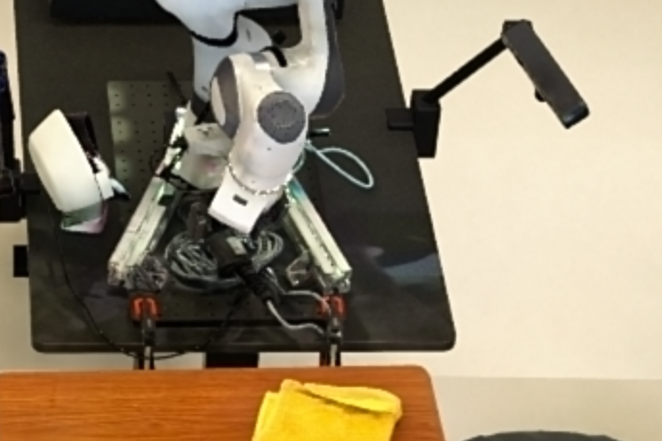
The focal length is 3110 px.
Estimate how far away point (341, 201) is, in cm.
462.8
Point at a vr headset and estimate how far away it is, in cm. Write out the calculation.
Position in the image: (76, 141)
Endpoints: (48, 117), (103, 226)
Size in pixels = √((103 - 48)² + (226 - 117)²) = 122 px
True size ≈ 17.8 cm
Distance = focal length · true size / size in pixels = 3110 · 17.8 / 122 = 453.8 cm
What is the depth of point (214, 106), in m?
4.220
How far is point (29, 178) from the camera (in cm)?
460.7
